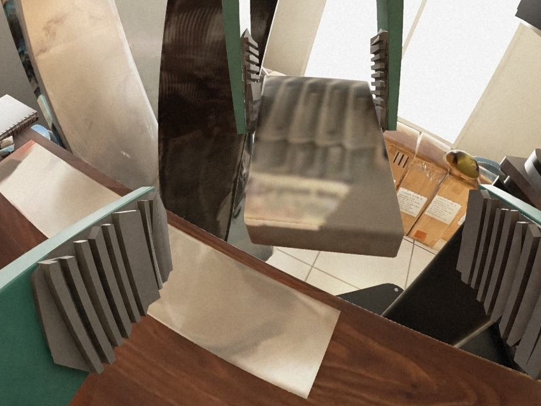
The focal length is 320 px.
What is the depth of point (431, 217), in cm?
161.8
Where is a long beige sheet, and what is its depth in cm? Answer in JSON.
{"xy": [272, 311], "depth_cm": 29.5}
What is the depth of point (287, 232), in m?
0.114
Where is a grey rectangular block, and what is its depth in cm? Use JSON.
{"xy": [318, 203], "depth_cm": 11.3}
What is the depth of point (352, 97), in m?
0.144
